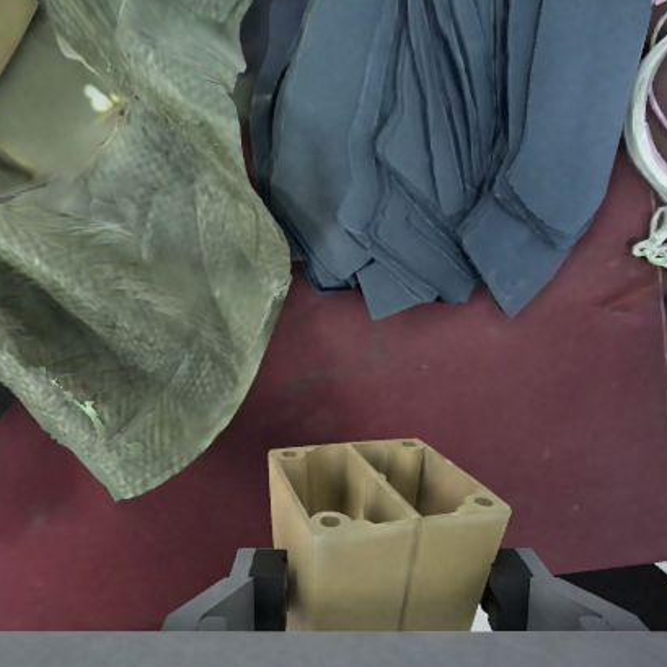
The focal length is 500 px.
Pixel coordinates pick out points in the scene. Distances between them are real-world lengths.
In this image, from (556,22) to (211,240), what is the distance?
19.4 cm

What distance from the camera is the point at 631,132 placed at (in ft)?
0.919

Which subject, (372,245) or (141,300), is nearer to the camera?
(141,300)

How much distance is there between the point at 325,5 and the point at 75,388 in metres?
0.206

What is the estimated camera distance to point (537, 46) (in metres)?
0.232

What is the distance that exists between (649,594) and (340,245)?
0.510m

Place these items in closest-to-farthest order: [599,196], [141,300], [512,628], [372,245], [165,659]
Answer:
[165,659] < [512,628] < [141,300] < [372,245] < [599,196]

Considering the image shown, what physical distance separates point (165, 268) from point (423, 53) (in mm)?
160

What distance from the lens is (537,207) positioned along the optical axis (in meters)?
0.264

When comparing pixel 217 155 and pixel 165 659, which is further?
pixel 217 155

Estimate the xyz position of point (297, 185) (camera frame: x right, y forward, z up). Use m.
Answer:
(-0.019, 0.264, 0.077)

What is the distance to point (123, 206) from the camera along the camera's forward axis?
10.12 inches

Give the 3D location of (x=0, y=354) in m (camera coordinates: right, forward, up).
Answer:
(-0.133, 0.198, -0.008)

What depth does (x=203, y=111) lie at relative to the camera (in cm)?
19.7

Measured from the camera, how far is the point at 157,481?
0.198 metres

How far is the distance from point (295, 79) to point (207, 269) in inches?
4.08

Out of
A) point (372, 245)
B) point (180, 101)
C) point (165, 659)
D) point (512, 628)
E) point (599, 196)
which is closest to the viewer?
point (165, 659)

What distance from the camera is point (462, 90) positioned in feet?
0.747

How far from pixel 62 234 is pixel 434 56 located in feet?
0.616

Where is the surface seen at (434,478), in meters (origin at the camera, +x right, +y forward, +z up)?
(0.033, 0.166, -0.048)

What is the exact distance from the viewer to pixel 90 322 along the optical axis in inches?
9.14

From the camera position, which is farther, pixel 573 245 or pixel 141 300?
pixel 573 245

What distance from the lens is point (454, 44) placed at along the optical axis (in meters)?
0.222
